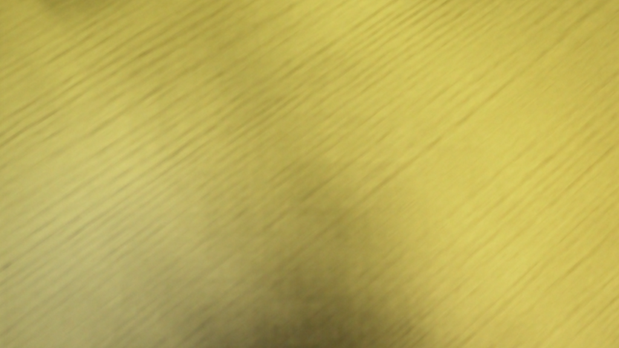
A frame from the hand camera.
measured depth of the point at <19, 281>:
175 millimetres
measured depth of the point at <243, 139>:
193 millimetres
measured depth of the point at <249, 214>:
189 millimetres
